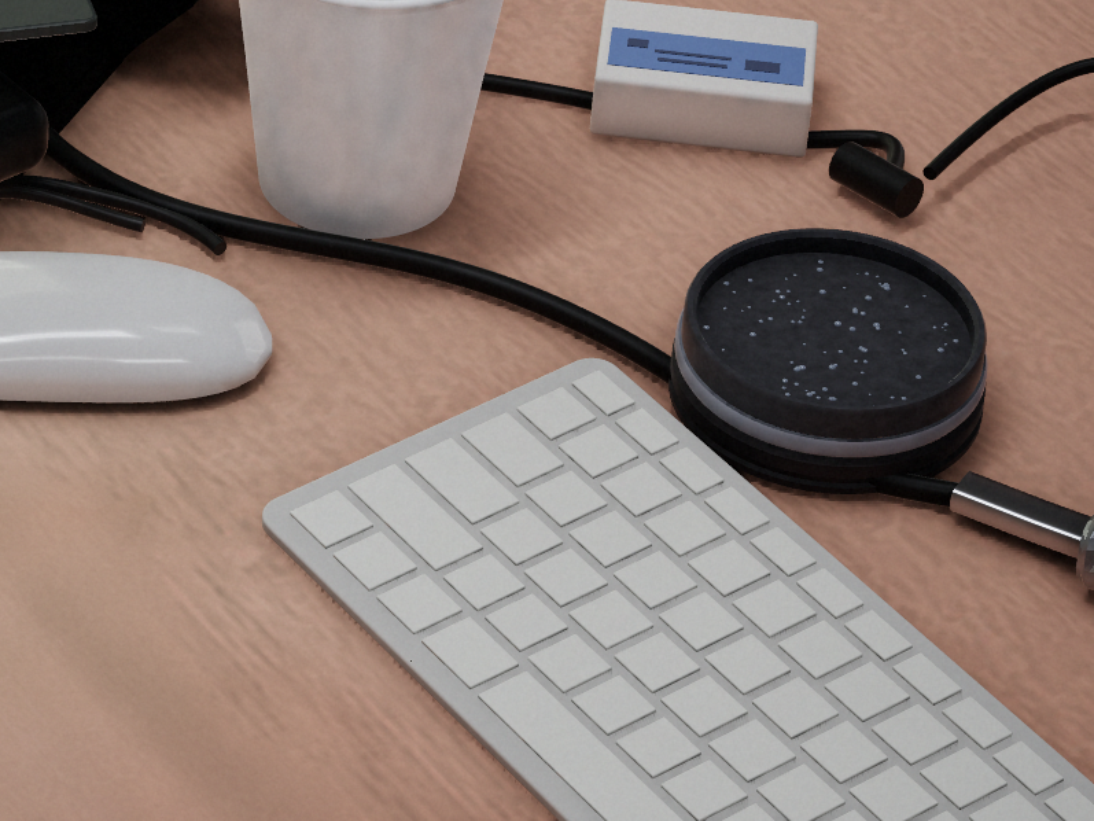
Does a 0.1 m opening suffice to grasp the small white box at (687, 56) across its width? Format: JSON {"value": true}
Now find how far the white computer mouse at (47, 320) is from the black round disc at (828, 341). In metres, please. Format: JSON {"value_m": 0.21}
Say the depth of the thick cable at (485, 279). In metres, please. Format: JSON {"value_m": 1.40}
